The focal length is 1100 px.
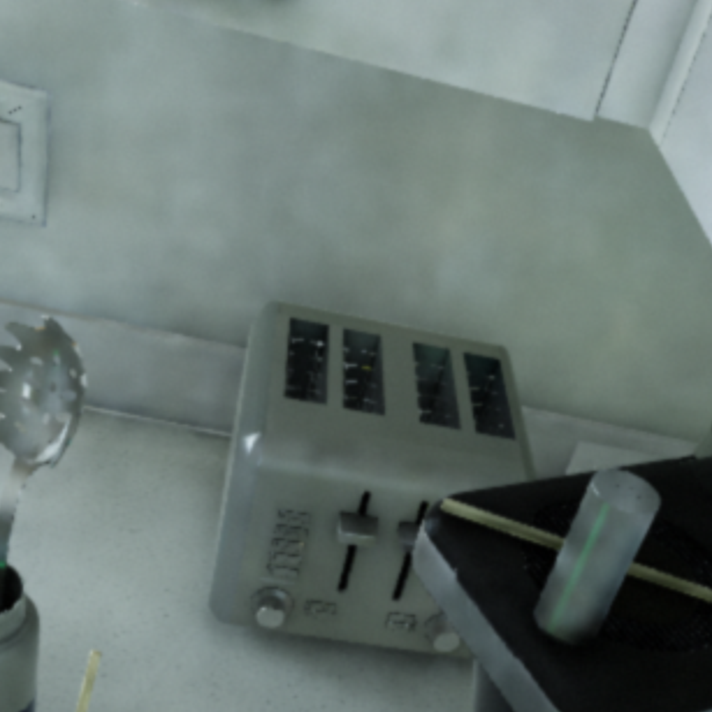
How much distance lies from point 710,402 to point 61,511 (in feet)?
2.192

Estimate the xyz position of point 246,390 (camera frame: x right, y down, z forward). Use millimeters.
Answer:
(-89, 32, 921)

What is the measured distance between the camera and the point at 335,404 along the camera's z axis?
0.905m

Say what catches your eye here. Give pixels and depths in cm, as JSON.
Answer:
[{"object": "steel cylinder", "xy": [608, 513], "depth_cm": 46.0}, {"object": "pasta server utensil", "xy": [49, 335], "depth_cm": 66.5}]

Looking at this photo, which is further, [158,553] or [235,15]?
[158,553]

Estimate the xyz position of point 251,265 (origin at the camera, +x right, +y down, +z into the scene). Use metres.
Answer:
(-0.098, -0.082, 1.093)

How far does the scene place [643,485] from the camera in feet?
1.562

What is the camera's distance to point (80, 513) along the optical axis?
40.17 inches

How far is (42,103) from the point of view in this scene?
101.9 cm

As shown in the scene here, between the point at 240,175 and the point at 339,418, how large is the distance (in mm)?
280

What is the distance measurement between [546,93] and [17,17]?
1.693 feet

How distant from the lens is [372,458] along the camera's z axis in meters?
0.854

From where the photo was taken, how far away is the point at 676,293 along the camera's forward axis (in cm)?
109.4

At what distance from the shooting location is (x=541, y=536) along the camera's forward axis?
55.6 cm

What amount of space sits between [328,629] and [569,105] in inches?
18.64

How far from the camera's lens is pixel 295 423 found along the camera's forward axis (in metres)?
0.869
